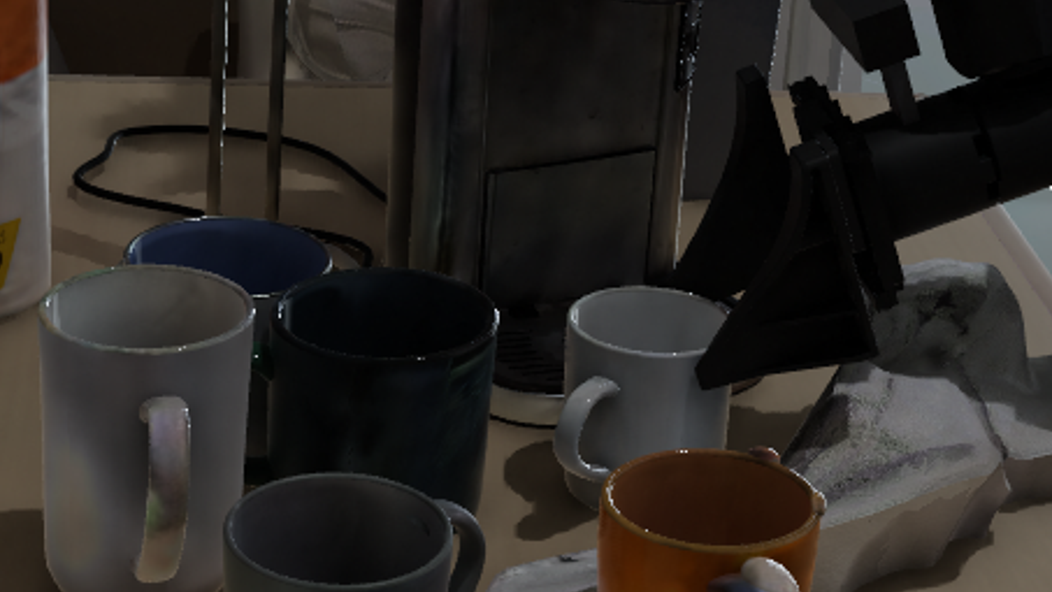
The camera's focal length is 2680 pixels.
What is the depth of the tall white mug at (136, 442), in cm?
109.0
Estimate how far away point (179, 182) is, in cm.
157.1
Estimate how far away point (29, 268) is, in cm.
138.3
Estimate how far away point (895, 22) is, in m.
1.144
